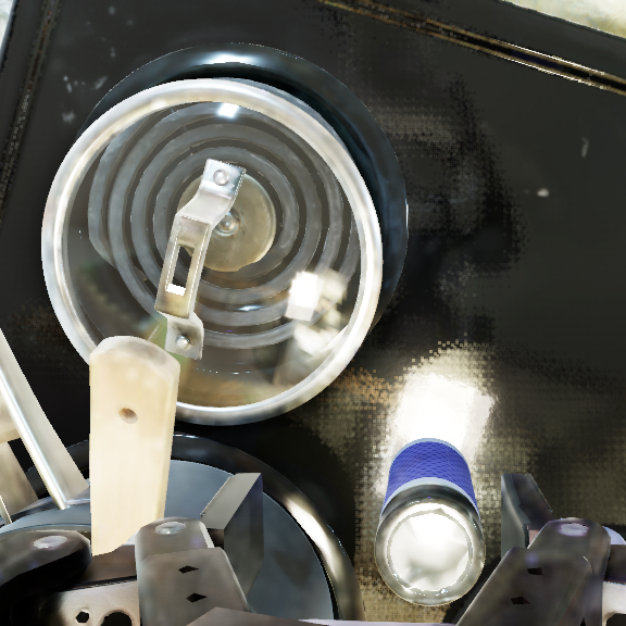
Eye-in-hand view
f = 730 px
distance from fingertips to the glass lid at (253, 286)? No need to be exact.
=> 21 centimeters.
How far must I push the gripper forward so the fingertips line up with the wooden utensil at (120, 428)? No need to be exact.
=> Still 5 centimeters.
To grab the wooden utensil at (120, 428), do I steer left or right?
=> For the wooden utensil at (120, 428), it's left.
